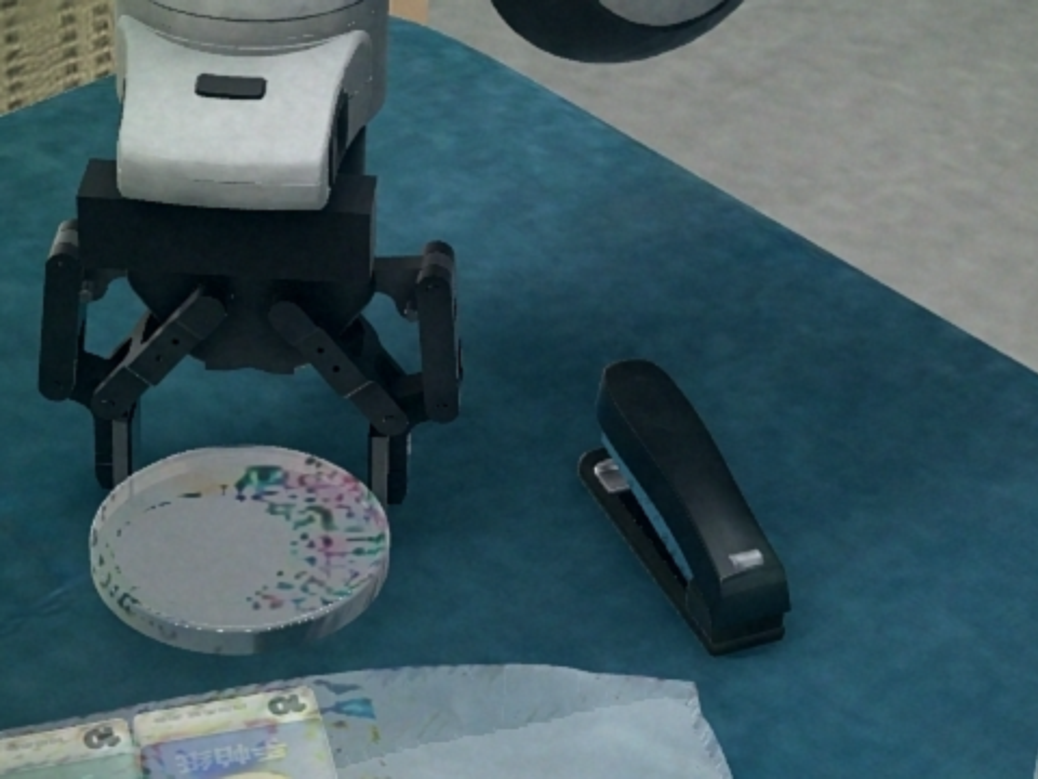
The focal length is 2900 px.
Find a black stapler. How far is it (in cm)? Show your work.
Pixel: (686, 470)
Endpoints: (599, 390), (778, 640)
Size in pixels = sqrt((778 - 599)^2 + (640 - 390)^2) = 307 px
Physical size ≈ 11.5 cm
Distance from the camera = focal length * physical size / size in pixels = 2900 * 11.5 / 307 = 108.6 cm
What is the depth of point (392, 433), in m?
1.014
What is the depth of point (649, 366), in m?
1.061
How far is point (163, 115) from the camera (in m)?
0.881
